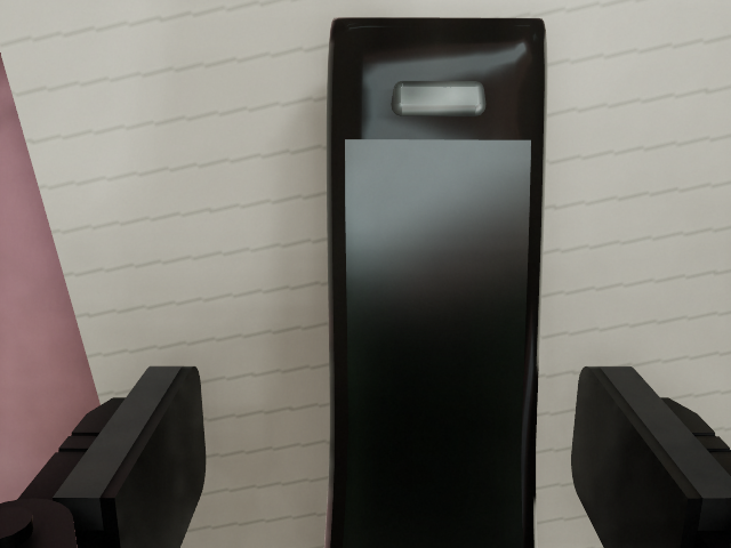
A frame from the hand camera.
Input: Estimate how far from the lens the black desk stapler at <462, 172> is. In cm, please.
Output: 8.2
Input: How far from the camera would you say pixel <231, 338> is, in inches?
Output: 5.1
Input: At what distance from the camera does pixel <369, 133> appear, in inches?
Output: 3.2
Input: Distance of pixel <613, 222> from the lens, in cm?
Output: 12.3
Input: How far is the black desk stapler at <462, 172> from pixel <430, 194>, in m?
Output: 0.004
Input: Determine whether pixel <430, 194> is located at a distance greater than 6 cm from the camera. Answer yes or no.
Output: Yes.
